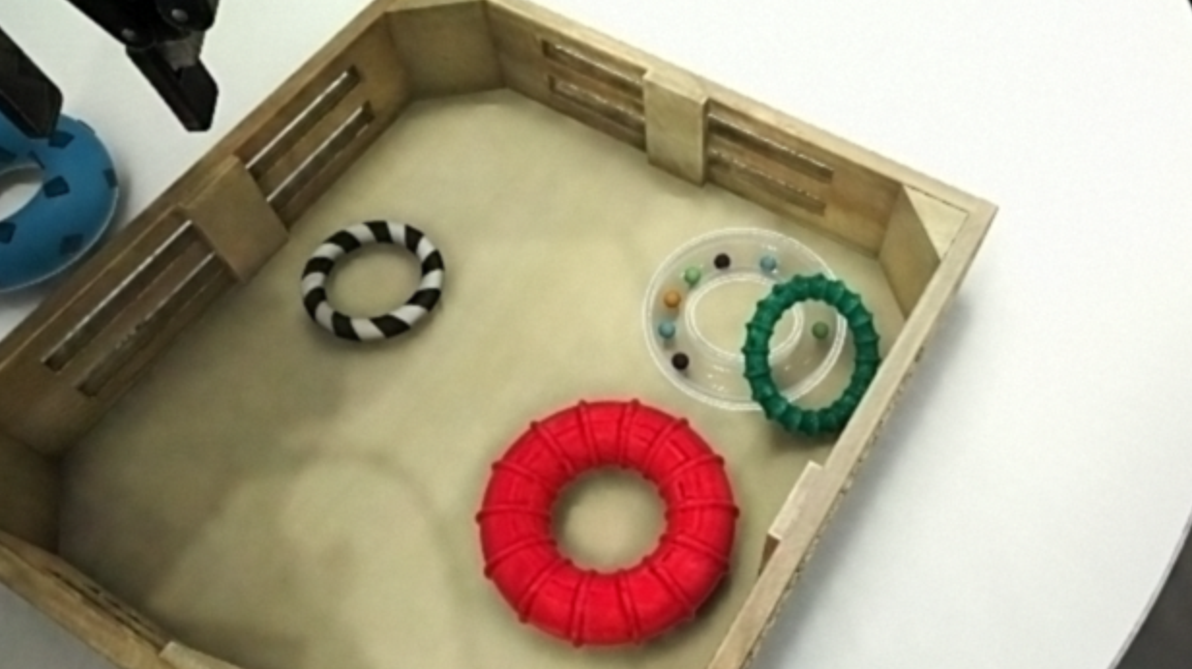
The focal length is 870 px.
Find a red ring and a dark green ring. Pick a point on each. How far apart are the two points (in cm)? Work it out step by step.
Red ring: pixel (554, 461), depth: about 32.0 cm
Dark green ring: pixel (865, 356), depth: about 34.9 cm
Difference in the image plane: about 12.7 cm
Depth difference = 34.9 - 32.0 = 2.9 cm
Total distance = sqrt(difference in the image plane^2 + depth difference^2) = sqrt(12.7^2 + 2.9^2) = 13.0 cm
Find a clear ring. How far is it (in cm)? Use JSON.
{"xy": [780, 256], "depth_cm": 36.3}
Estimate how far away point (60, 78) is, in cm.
43.6
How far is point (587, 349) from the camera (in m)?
0.368
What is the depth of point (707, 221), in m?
0.397
